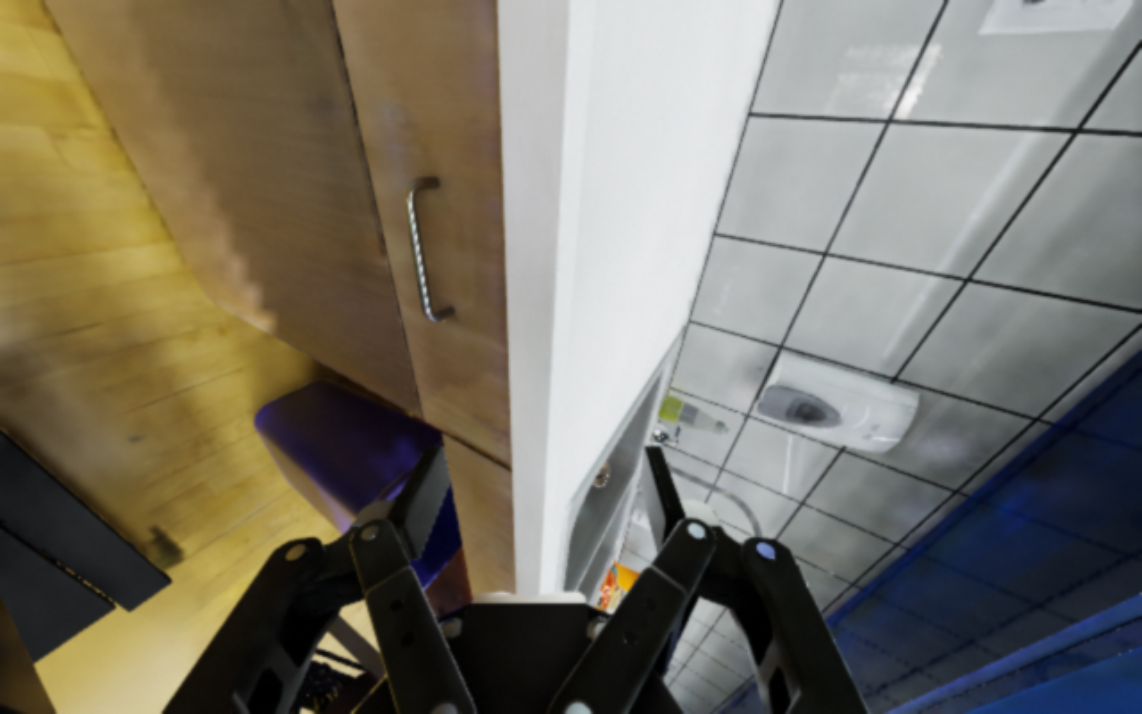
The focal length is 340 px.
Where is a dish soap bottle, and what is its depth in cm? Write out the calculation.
Position in the image: (693, 415)
Opposite edges: (662, 404), (713, 430)
Span in the image = √((713 - 662)² + (430 - 404)²) = 57 px
Actual span ≈ 13.2 cm
Depth = focal length · actual span / span in the image = 340 · 13.2 / 57 = 78.7 cm
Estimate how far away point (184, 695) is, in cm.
7.1
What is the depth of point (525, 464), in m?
0.300
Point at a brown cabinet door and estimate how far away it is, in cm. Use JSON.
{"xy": [202, 83], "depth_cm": 33.4}
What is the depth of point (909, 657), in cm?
69.5
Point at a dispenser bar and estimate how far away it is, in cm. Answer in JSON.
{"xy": [791, 406], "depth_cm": 67.9}
